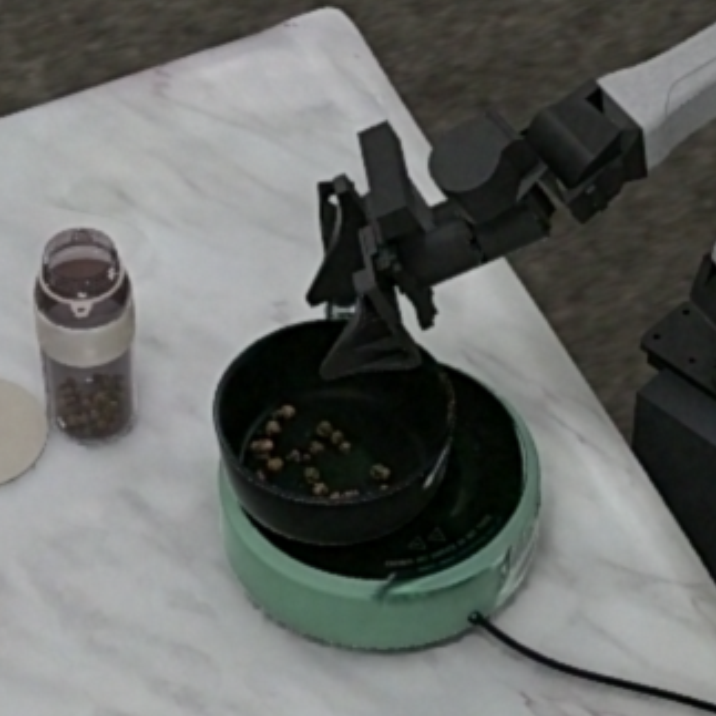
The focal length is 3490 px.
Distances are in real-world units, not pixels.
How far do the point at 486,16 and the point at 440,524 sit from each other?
5.505 feet

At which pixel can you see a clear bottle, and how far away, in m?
(94,402), 2.897 m

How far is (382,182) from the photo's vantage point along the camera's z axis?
8.382 feet

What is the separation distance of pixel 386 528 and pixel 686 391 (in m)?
0.371

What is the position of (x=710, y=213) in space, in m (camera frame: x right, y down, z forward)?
(0.417, -0.171, 4.124)

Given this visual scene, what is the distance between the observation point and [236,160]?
316.6cm

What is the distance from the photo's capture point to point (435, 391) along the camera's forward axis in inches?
110.32

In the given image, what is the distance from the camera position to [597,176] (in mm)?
2586

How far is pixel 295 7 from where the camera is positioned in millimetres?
4364

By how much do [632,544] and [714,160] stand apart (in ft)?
4.542

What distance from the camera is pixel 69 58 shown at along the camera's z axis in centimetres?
430.1

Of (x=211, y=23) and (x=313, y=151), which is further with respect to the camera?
(x=211, y=23)

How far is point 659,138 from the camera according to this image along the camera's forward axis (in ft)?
8.558

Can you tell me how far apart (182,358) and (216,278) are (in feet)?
0.320

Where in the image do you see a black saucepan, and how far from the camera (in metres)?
(373, 417), 2.844 metres

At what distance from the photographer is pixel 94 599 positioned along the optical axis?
9.290ft

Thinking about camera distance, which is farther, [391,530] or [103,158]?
[103,158]

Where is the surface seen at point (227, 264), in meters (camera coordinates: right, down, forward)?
(-0.116, -0.082, 3.080)
